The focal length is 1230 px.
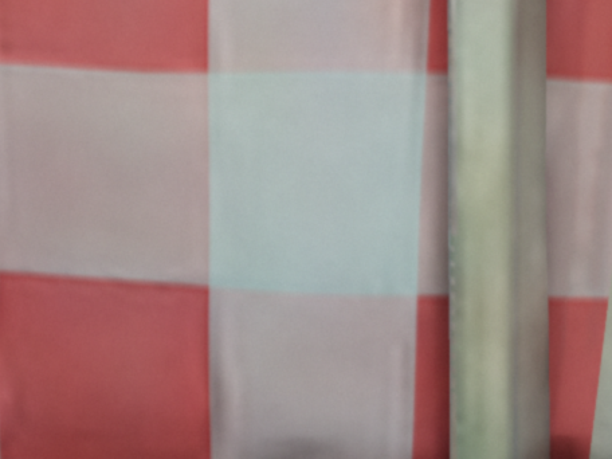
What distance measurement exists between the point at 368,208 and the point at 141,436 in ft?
0.211

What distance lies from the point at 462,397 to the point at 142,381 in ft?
0.204

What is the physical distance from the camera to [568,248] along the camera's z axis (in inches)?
8.72

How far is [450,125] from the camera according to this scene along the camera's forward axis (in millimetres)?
208

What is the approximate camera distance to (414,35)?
214mm

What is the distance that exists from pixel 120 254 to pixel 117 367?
0.072 feet

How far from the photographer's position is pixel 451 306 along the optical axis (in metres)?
0.216

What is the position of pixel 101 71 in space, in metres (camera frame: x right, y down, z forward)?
(-0.036, -0.028, 0.226)

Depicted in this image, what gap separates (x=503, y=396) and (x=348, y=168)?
1.96 inches

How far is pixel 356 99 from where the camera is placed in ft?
0.718

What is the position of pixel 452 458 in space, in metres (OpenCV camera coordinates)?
(0.027, 0.042, 0.223)

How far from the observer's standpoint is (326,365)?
234 mm

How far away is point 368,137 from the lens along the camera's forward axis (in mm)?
220

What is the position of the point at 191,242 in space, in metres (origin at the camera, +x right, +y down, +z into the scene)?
(-0.021, 0.002, 0.232)

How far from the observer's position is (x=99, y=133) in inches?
9.03

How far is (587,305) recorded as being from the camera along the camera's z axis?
22.6 cm

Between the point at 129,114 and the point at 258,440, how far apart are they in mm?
67

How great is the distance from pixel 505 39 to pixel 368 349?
0.066 metres
